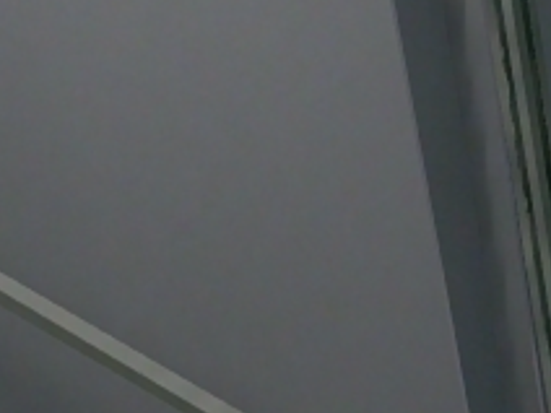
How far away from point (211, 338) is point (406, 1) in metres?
0.59

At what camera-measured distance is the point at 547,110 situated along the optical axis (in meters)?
1.39

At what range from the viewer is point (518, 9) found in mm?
1347

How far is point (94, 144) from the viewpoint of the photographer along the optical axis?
192.3cm

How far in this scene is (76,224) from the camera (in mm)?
2016

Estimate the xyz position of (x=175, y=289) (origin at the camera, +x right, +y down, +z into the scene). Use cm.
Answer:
(-11.1, 9.3, 190.0)

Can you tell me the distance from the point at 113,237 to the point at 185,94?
0.888 feet

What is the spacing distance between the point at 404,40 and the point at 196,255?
1.666 feet

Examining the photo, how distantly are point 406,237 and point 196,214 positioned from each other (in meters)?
0.32

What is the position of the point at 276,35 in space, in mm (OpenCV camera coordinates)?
(1, -163, 1618)

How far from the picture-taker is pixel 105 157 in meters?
1.92

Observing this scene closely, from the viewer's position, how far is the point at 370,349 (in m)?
1.67

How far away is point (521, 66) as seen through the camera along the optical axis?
4.456 feet

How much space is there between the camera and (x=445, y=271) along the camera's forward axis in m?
1.48

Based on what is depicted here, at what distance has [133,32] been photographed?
179.1 cm

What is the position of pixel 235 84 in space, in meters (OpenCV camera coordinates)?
(-0.040, -0.122, 1.692)
